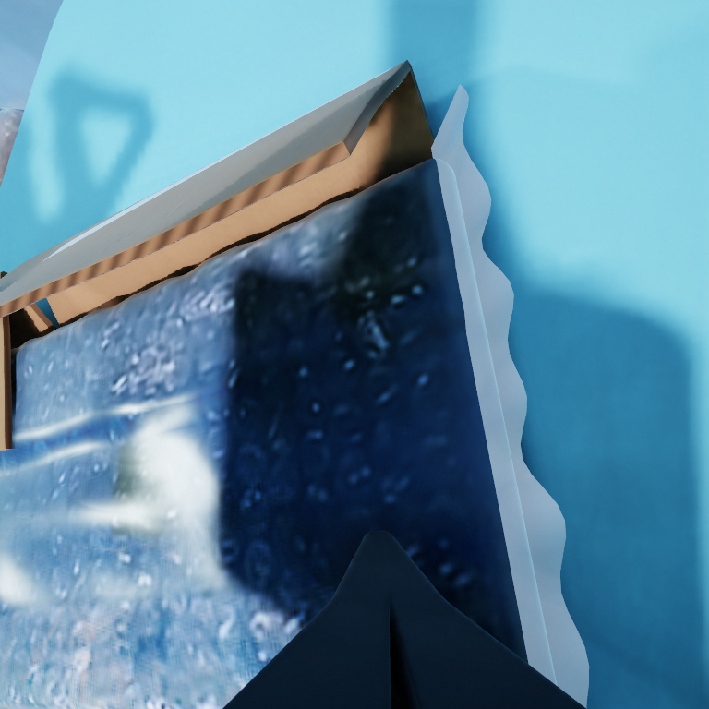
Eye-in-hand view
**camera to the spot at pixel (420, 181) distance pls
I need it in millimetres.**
Close to 133 millimetres.

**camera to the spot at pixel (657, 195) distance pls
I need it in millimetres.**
Close to 122 millimetres.

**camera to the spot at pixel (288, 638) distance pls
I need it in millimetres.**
Close to 133 millimetres.

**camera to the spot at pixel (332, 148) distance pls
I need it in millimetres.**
Close to 92 millimetres.

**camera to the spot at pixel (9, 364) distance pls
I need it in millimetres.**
Close to 210 millimetres.

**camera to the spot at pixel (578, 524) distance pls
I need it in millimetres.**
Close to 120 millimetres.

